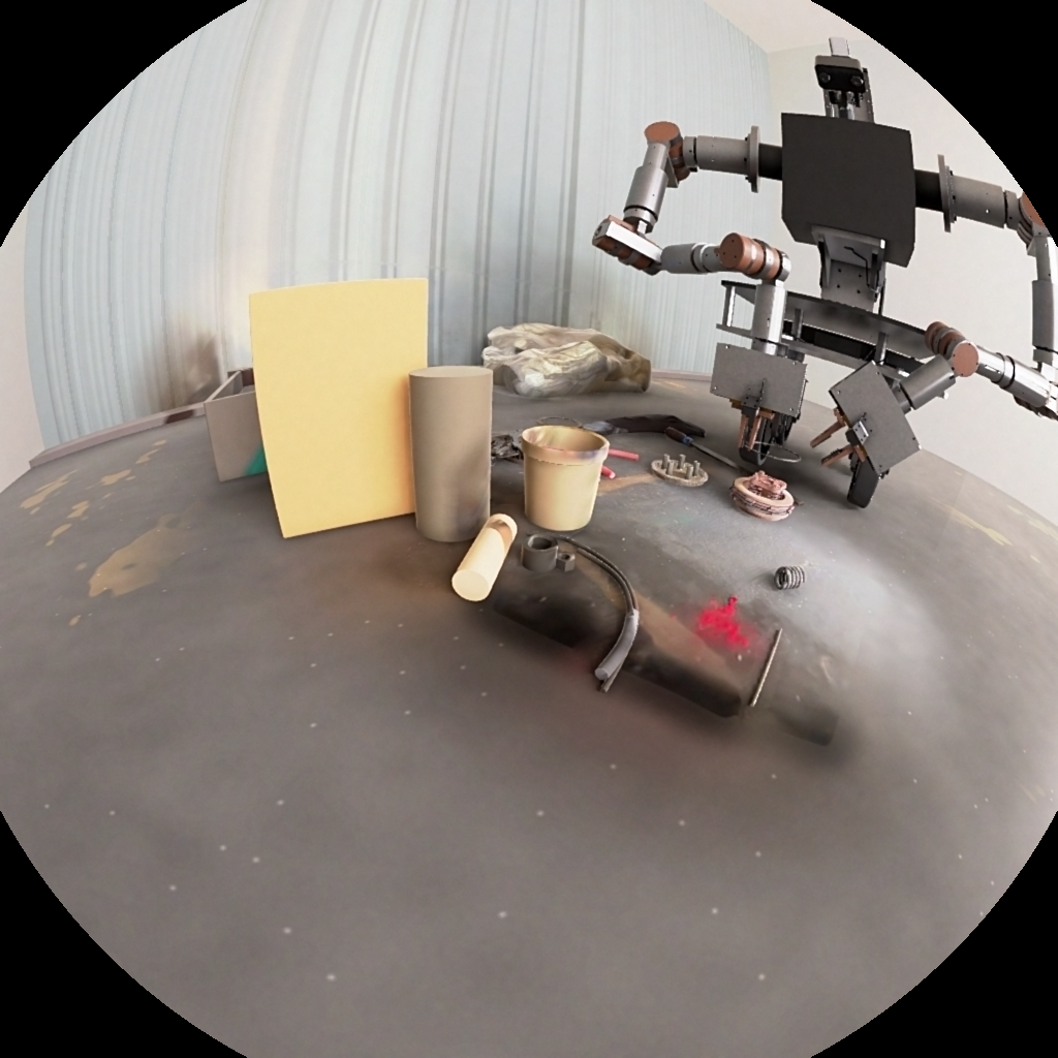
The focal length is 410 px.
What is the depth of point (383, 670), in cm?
30.2
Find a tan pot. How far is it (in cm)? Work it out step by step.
Pixel: (547, 500)
Edge pixels: (524, 478), (598, 478)
Span in pixels = 598 - 524 = 74 px
Actual span ≈ 9.2 cm
Distance from the camera = focal length · actual span / span in pixels = 410 · 9.2 / 74 = 51.0 cm
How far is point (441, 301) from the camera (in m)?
1.480
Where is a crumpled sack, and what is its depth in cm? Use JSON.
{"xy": [514, 366], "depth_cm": 121.1}
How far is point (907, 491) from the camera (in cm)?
82.4
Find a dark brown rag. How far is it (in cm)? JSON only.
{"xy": [627, 426], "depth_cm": 93.5}
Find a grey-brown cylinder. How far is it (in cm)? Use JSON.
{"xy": [454, 412], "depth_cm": 40.2}
